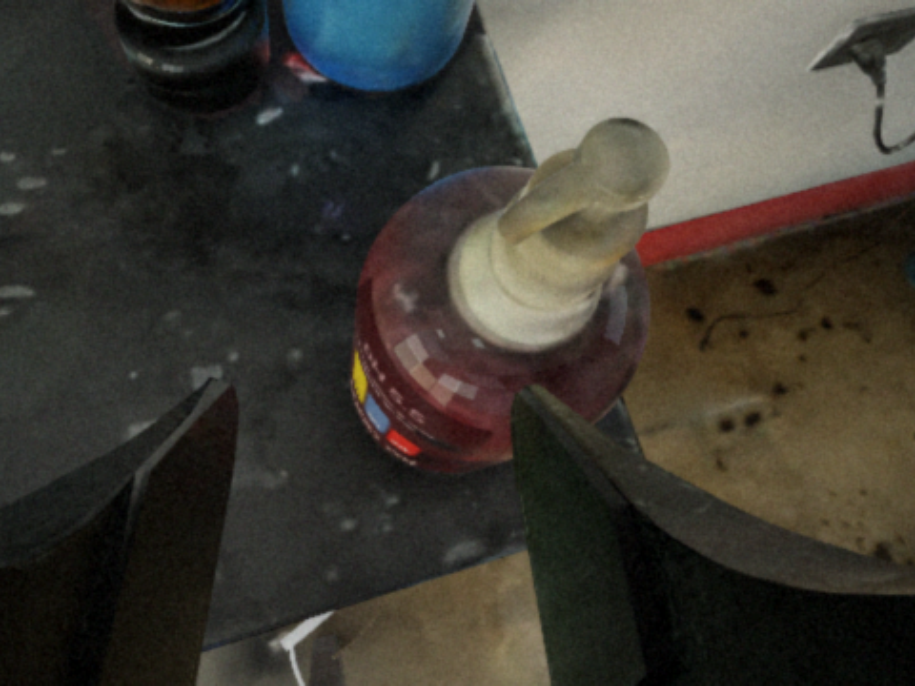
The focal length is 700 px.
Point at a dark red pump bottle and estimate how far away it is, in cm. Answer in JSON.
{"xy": [534, 263], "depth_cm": 17.2}
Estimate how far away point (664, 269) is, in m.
1.520
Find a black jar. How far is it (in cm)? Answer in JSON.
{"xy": [239, 54], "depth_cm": 36.1}
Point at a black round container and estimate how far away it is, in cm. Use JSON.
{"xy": [223, 20], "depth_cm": 35.4}
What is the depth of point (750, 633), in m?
0.062
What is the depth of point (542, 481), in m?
0.123
